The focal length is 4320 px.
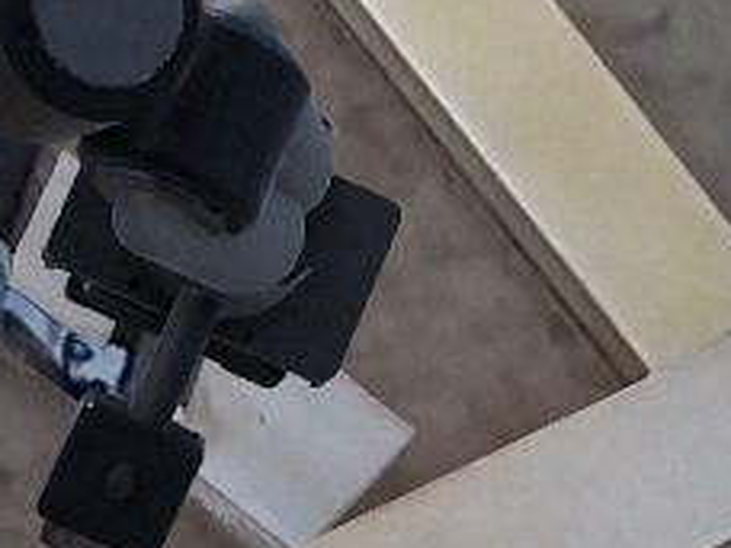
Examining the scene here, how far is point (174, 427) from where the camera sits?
135.9 centimetres

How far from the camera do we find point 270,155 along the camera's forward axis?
1.273 meters

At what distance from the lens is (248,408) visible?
159.3cm

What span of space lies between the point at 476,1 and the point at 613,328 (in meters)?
0.156

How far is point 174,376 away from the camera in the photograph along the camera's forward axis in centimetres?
135.0

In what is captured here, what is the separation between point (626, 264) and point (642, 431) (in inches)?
3.03

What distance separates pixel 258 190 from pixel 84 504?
13.7cm

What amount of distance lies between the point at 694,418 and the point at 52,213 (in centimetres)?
26.0

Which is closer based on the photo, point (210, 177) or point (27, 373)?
point (210, 177)

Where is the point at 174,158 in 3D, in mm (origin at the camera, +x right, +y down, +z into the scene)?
(-55, -34, 1254)

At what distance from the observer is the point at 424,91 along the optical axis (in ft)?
5.617

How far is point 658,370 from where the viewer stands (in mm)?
1668

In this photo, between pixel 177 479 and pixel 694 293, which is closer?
pixel 177 479

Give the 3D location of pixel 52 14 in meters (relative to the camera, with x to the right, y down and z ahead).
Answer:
(-0.088, -0.073, 1.210)

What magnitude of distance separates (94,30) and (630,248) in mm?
518

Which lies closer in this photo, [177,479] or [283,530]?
[177,479]

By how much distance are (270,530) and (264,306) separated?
21.3cm

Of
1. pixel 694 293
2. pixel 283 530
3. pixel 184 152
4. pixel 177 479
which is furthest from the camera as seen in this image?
pixel 694 293

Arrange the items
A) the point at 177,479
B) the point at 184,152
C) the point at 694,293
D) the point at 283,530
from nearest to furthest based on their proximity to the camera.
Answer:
the point at 184,152 → the point at 177,479 → the point at 283,530 → the point at 694,293

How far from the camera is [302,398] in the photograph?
160.3 centimetres

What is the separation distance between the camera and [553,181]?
1.703 meters

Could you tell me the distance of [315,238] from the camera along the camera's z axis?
1342 mm

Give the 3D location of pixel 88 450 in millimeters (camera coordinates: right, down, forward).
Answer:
(-87, 55, 1346)
